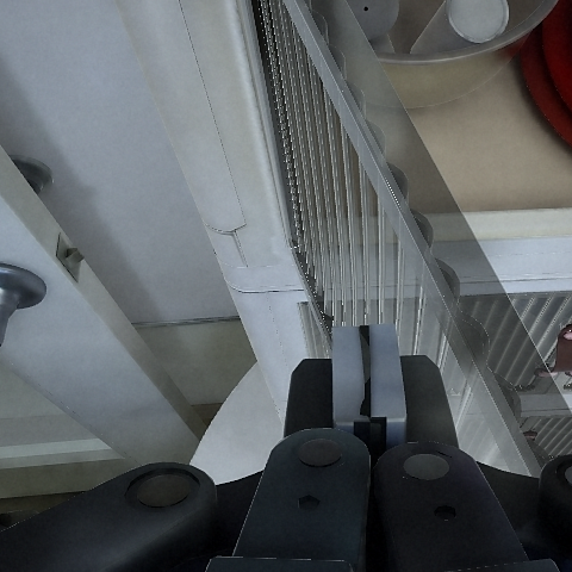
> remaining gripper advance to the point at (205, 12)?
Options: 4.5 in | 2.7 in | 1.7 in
4.5 in
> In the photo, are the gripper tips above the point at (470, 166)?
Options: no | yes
no
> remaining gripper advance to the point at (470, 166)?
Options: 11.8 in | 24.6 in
11.8 in
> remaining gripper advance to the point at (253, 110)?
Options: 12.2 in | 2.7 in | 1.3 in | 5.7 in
5.7 in
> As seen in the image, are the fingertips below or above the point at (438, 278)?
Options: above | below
below
